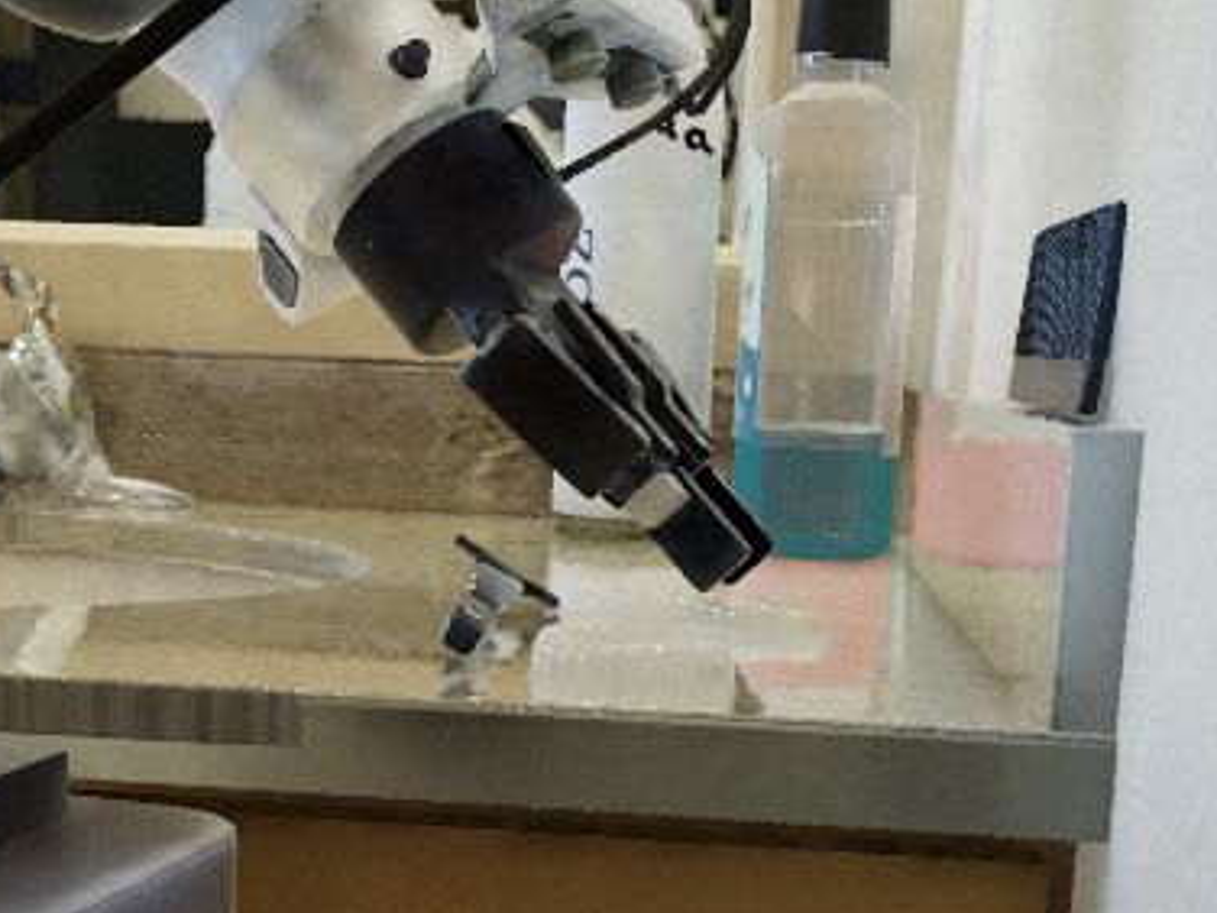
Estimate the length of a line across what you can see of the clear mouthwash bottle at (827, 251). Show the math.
True span ≈ 22.8 cm
Endpoints: (811, 559), (838, 58)
Apparent span = √((838 − 811)² + (559 − 58)²) = 502 px
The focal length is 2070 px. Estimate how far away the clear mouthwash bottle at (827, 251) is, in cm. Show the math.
Depth = focal length × true span / apparent span = 2070 × 22.8 / 502 = 94.0 cm
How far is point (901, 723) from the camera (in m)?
0.538
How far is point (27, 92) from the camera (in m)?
1.110
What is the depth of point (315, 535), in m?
0.955
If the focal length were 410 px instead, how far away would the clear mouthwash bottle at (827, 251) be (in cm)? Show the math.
Depth = focal length × true span / apparent span = 410 × 22.8 / 502 = 18.6 cm
